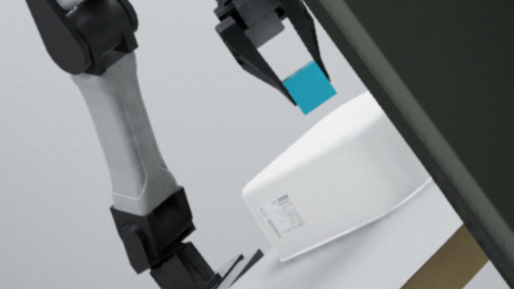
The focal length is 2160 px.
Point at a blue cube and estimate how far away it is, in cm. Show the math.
Location: (305, 88)
Edges: (297, 70), (320, 104)
Apparent size = sqrt((320 - 297)^2 + (104 - 70)^2) = 41 px
Real size ≈ 4.4 cm
Distance = focal length * real size / apparent size = 2160 * 4.4 / 41 = 231.8 cm
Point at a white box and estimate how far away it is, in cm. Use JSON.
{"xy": [308, 182], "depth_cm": 229.0}
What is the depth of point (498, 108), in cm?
94.3
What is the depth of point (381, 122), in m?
2.226
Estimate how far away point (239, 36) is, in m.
2.160
